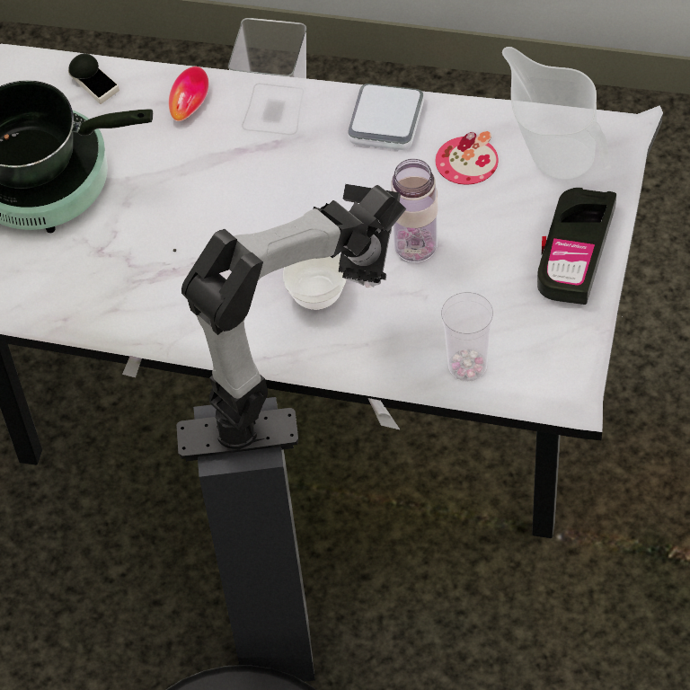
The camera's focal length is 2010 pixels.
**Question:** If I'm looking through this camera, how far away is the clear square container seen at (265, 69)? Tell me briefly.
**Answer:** Roughly 12.4 ft from the viewpoint.

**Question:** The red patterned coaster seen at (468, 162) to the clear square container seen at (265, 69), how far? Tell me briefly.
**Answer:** roughly 1.4 ft

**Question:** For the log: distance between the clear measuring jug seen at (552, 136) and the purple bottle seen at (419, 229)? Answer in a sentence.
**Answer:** My estimate is 1.0 ft.

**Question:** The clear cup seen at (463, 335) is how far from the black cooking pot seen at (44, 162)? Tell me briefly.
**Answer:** approx 2.7 ft

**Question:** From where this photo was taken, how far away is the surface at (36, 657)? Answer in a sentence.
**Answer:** The surface at (36, 657) sits about 13.2 ft away.

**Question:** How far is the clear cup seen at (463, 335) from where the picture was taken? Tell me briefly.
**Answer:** Maybe 10.7 ft.

